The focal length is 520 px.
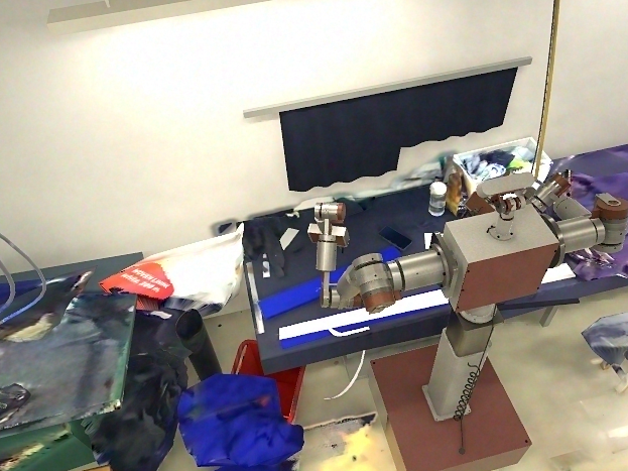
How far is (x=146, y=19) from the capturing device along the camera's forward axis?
1486mm

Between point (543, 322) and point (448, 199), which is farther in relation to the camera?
point (543, 322)

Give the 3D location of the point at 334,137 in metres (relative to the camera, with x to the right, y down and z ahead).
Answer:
(0.092, -0.448, 2.369)

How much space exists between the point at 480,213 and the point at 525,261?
0.886 metres

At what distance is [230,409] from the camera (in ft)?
7.793

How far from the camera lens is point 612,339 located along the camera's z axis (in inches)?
102.17

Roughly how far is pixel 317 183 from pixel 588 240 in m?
1.291

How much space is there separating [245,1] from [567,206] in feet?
4.263

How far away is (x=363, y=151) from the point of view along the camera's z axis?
2476 millimetres

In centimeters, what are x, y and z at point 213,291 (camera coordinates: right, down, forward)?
(-47.4, 26.6, 243.4)

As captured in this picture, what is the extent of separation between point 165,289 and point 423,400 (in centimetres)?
132.2

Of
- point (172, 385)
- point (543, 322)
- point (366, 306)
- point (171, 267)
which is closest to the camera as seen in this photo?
point (366, 306)

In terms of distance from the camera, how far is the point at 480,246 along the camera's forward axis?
1.516 m

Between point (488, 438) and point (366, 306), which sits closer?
point (366, 306)

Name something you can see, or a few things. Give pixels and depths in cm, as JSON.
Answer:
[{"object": "white sack", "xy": [200, 266], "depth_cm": 233.8}, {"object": "long white strip", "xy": [424, 299], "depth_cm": 230.2}, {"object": "folded blue cloth", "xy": [299, 292], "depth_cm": 235.5}]

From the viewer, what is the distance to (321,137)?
233.3 centimetres

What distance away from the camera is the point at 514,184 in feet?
4.739

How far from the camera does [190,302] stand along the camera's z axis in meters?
2.478
